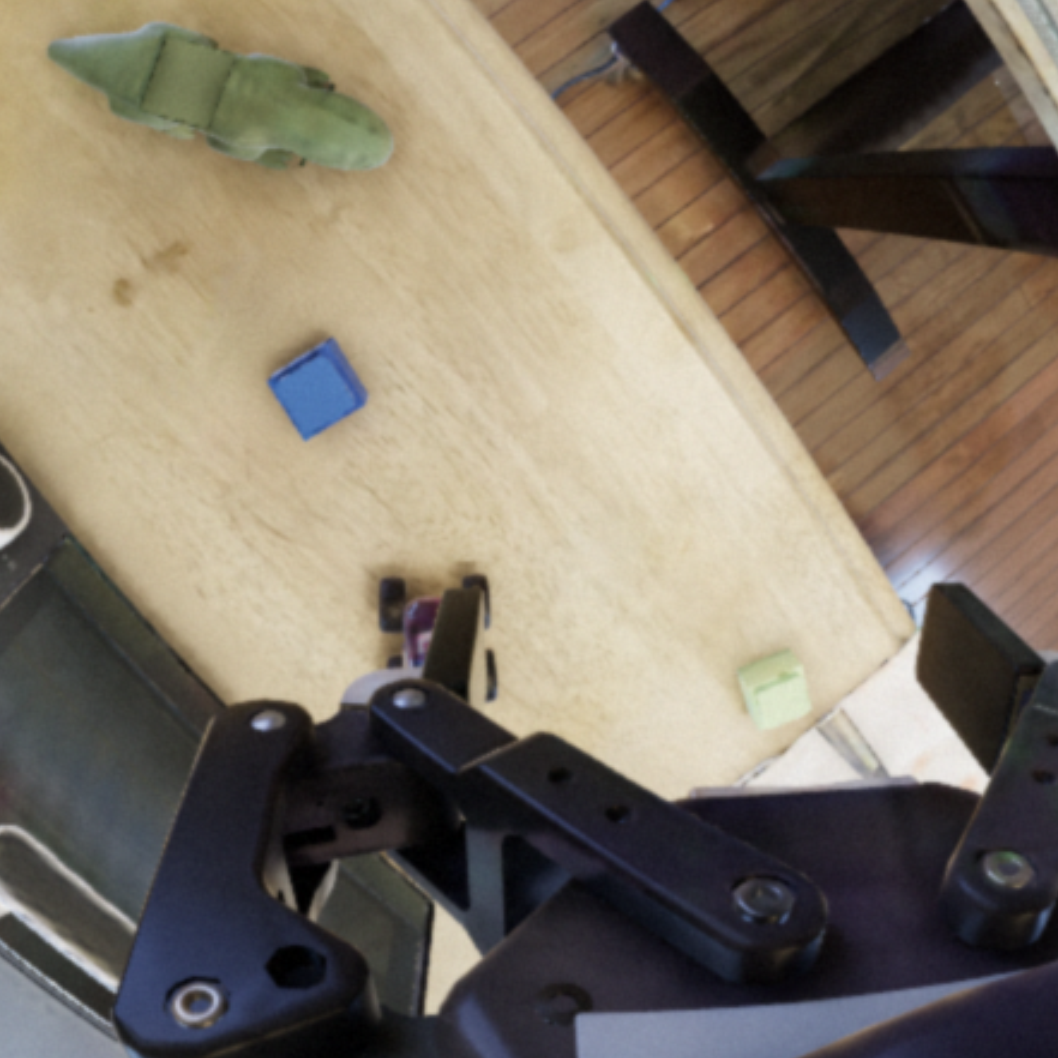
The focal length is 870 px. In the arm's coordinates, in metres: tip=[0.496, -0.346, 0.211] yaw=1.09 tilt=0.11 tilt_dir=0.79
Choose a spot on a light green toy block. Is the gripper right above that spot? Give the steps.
Light green toy block: pixel (776, 692)
Where the gripper would land: (555, 373)
Error right in the image ≈ 0.114 m
Error up in the image ≈ -0.164 m
Image right, in the arm's axes = (cos(yaw), sin(yaw)) = (cos(1.09), sin(1.09)) = (0.462, 0.887)
Image up, in the arm's axes = (-sin(yaw), cos(yaw)) = (-0.887, 0.462)
Move = error right * image right + error up * image up = 0.114 * (0.462, 0.887) + (-0.164) * (-0.887, 0.462) = (0.198, 0.025) m
Target = tip + move = (0.496, -0.346) + (0.198, 0.025) = (0.694, -0.321) m
Distance to move = sqrt(0.198^2 + 0.025^2) = 0.200 m
Lined up (within 0.02 m)? 0.200 >= 0.02, so no
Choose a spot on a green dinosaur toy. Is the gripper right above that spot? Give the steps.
Green dinosaur toy: pixel (157, 70)
Where the gripper would land: (555, 373)
Error right in the image ≈ -0.158 m
Error up in the image ≈ 0.137 m
Image right, in the arm's axes = (cos(yaw), sin(yaw)) = (cos(1.09), sin(1.09)) = (0.462, 0.887)
Image up, in the arm's axes = (-sin(yaw), cos(yaw)) = (-0.887, 0.462)
Move = error right * image right + error up * image up = -0.158 * (0.462, 0.887) + 0.137 * (-0.887, 0.462) = (-0.195, -0.077) m
Target = tip + move = (0.496, -0.346) + (-0.195, -0.077) = (0.301, -0.423) m
Distance to move = sqrt((-0.195)^2 + (-0.077)^2) = 0.210 m
Lined up (within 0.02 m)? 0.210 >= 0.02, so no
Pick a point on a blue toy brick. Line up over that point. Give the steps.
Blue toy brick: pixel (303, 385)
Where the gripper would land: (555, 373)
Error right in the image ≈ -0.110 m
Error up in the image ≈ 0.003 m
Image right, in the arm's axes = (cos(yaw), sin(yaw)) = (cos(1.09), sin(1.09)) = (0.462, 0.887)
Image up, in the arm's axes = (-sin(yaw), cos(yaw)) = (-0.887, 0.462)
Move = error right * image right + error up * image up = -0.110 * (0.462, 0.887) + 0.003 * (-0.887, 0.462) = (-0.053, -0.096) m
Target = tip + move = (0.496, -0.346) + (-0.053, -0.096) = (0.443, -0.442) m
Distance to move = sqrt((-0.053)^2 + (-0.096)^2) = 0.110 m
Already lined up (within 0.02 m)? 0.110 >= 0.02, so no
